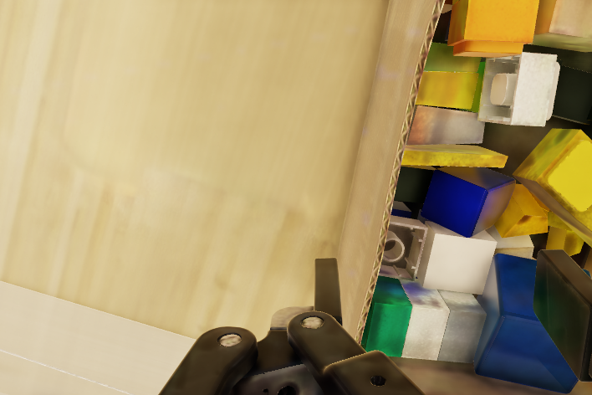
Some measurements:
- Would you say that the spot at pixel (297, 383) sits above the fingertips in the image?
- No.
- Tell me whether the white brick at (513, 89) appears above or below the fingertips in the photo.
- The white brick at (513, 89) appears above the fingertips in the photo.
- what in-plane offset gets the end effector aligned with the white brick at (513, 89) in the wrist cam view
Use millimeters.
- You point straight at the white brick at (513, 89) after moving 52 millimetres to the right and 45 millimetres up.
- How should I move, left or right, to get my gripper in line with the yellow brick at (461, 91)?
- From the hand's current position, the yellow brick at (461, 91) is to the right.
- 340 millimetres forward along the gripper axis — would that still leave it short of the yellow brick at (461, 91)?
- no
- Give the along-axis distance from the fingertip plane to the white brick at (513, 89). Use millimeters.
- The remaining forward travel before the fingers are even with the white brick at (513, 89) is 108 millimetres.
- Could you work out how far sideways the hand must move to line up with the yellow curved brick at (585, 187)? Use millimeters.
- Laterally, the yellow curved brick at (585, 187) lies away from the gripper tips by 91 millimetres to the right.
